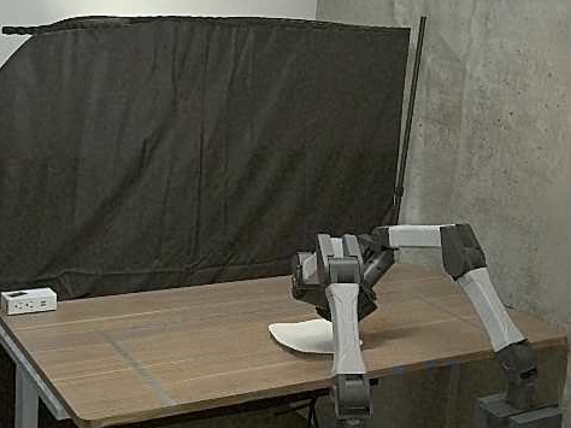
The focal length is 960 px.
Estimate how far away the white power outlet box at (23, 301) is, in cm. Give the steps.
Actual size ~ 15.0 cm
Opposite edges: (1, 304), (56, 299)
Size in pixels = sqrt((56 - 1)**2 + (304 - 299)**2) = 55 px
Distance from the camera = focal length * actual size / size in pixels = 960 * 15.0 / 55 = 261.8 cm
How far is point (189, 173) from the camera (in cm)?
295.9
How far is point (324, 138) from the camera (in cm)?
316.7
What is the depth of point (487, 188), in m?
3.066
